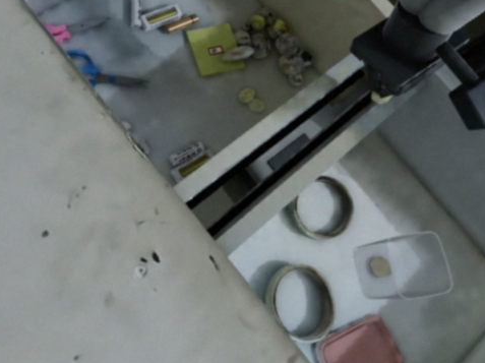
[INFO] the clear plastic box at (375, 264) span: 114mm
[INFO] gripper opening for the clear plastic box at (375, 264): 81mm
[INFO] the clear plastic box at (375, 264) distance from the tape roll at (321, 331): 109mm
